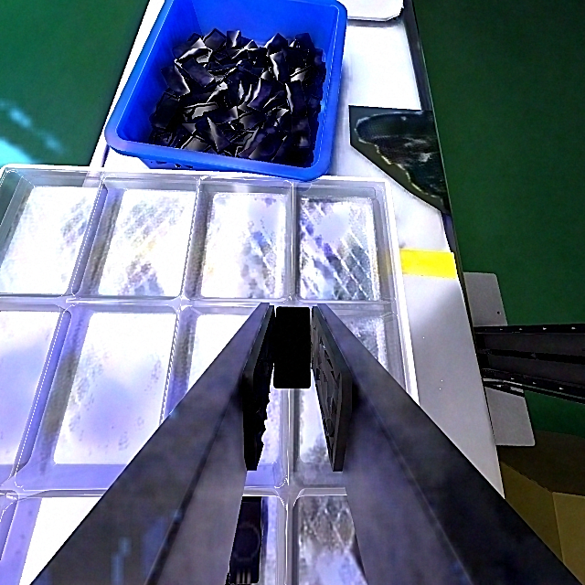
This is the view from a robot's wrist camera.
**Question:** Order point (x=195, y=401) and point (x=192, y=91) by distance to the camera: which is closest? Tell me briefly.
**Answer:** Point (x=195, y=401) is nearer the lens.

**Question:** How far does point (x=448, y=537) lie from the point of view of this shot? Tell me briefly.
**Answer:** About 13 mm from the camera.

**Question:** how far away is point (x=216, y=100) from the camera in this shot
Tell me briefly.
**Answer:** Looks like 167 mm.

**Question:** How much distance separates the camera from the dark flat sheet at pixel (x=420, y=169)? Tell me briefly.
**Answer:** 172 mm or so.

